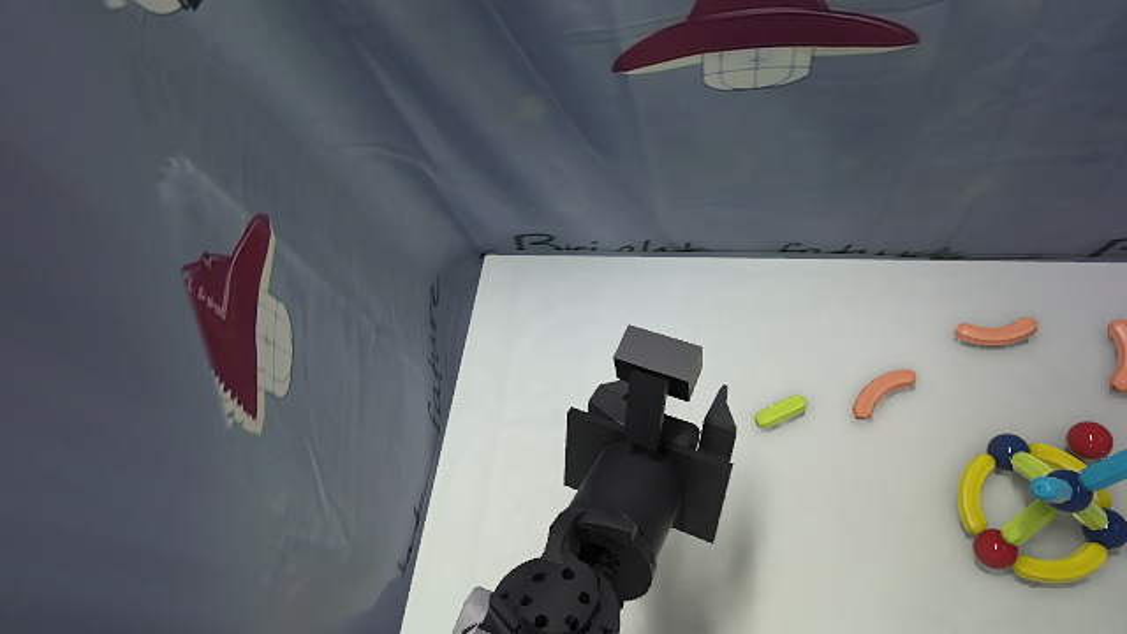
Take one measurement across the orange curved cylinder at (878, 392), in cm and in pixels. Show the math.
Actual size ~ 7.2 cm
Endpoints: (852, 412), (909, 369)
Size in the image = sqrt((909 - 852)**2 + (412 - 369)**2) = 71 px
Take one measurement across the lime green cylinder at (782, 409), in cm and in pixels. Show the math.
Actual size ~ 5.6 cm
Endpoints: (755, 423), (805, 399)
Size in the image = sqrt((805 - 755)**2 + (423 - 399)**2) = 55 px
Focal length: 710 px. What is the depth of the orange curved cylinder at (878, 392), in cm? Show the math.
Distance = focal length * actual size / size in the image = 710 * 7.2 / 71 = 72.0 cm
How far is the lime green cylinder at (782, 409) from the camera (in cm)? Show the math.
Distance = focal length * actual size / size in the image = 710 * 5.6 / 55 = 72.3 cm
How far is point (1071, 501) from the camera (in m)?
0.555
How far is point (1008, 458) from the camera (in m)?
0.642
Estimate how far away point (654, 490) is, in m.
0.394
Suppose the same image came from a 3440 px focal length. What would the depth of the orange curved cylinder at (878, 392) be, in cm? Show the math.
Distance = focal length * actual size / size in the image = 3440 * 7.2 / 71 = 348.8 cm
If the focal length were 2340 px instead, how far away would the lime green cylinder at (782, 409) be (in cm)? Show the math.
Distance = focal length * actual size / size in the image = 2340 * 5.6 / 55 = 238.3 cm
